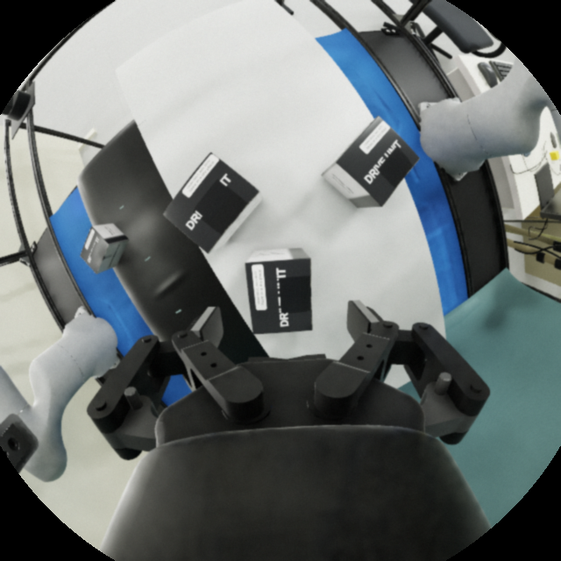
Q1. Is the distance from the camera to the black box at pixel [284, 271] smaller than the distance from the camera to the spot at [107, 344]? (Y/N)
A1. Y.

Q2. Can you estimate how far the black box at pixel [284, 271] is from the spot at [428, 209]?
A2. 395 millimeters.

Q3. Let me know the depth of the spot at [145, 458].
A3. 25 millimeters.

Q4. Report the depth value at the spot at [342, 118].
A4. 172 millimeters.

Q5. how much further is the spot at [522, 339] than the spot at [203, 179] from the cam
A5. 115 millimeters.

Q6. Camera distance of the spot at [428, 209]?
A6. 374 millimeters.

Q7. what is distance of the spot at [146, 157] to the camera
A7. 265 millimeters.

